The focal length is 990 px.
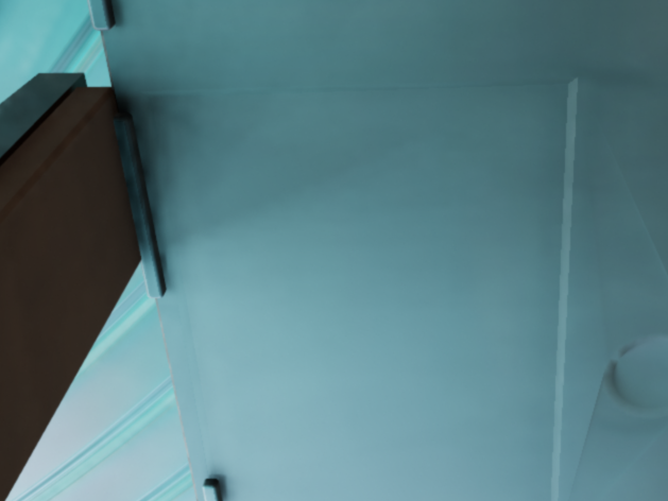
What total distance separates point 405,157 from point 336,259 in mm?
12

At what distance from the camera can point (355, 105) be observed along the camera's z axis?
82 mm

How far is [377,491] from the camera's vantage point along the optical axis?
0.101m

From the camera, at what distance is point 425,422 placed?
9.6cm

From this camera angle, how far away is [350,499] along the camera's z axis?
10.2cm

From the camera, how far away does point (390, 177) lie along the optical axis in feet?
0.277

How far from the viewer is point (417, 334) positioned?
0.300ft

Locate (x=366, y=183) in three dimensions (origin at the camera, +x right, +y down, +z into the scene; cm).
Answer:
(0.3, -0.6, 8.5)

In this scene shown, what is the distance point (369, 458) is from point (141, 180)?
36mm

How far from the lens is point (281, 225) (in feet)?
0.288

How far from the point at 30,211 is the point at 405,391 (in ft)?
0.135

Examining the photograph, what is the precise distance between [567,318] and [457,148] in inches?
0.76

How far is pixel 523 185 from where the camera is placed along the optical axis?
8.3cm

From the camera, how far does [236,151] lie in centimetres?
8.5

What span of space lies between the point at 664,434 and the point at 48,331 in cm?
5.8

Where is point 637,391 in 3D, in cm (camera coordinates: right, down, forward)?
(2.9, 1.3, 9.2)

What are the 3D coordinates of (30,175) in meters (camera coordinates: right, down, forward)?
(-0.020, -0.005, 0.069)
